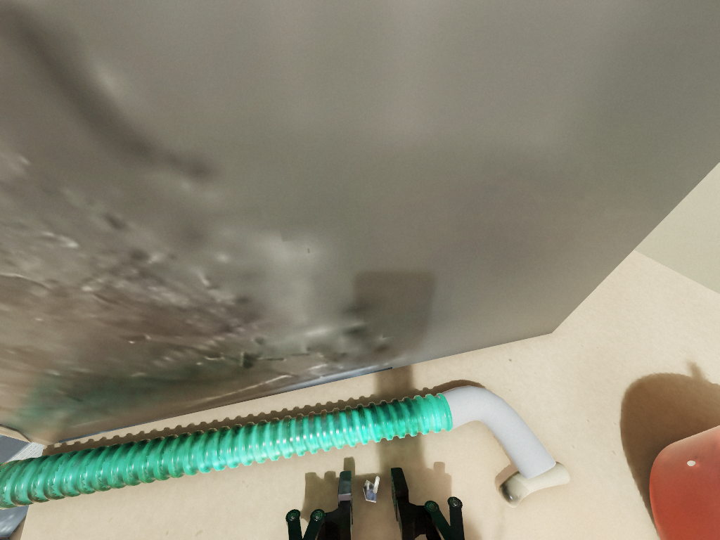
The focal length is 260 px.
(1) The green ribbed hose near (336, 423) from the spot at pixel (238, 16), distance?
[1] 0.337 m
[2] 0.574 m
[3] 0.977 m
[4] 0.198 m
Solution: 4
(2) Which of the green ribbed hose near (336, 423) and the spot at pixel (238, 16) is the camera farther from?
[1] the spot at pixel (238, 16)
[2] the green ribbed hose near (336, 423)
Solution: 2
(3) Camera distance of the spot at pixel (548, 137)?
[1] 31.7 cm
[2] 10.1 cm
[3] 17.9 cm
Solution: 2
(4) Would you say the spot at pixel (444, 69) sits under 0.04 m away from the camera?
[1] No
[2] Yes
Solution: 1
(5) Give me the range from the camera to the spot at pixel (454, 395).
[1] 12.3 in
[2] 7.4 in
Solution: 2
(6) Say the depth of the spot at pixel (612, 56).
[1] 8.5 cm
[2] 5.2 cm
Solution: 1
